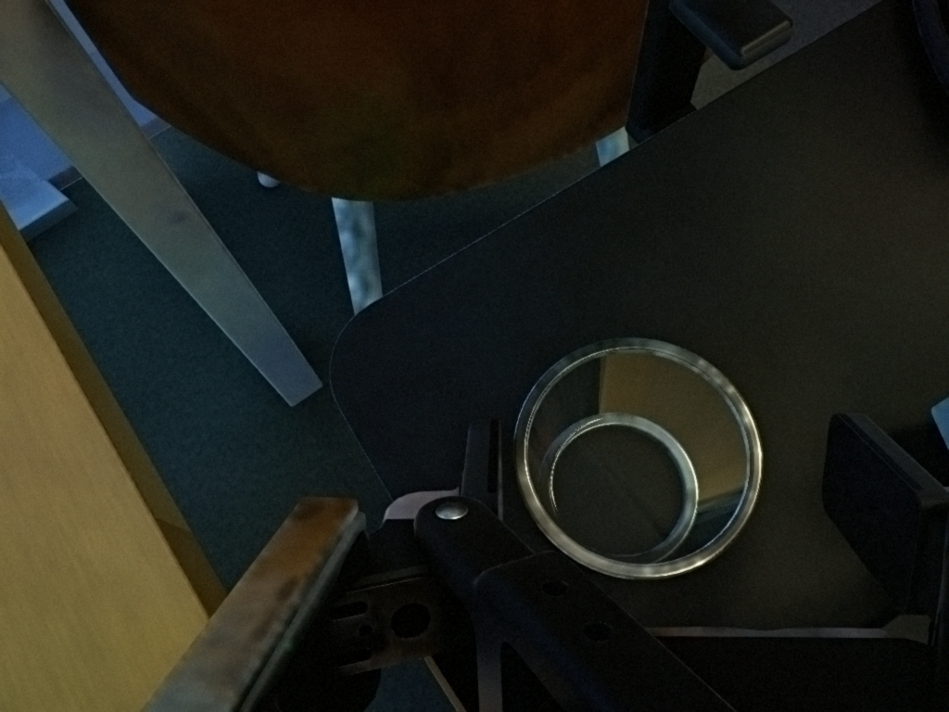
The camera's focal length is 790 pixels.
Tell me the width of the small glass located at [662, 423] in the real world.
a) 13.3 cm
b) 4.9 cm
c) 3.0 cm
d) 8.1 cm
b)
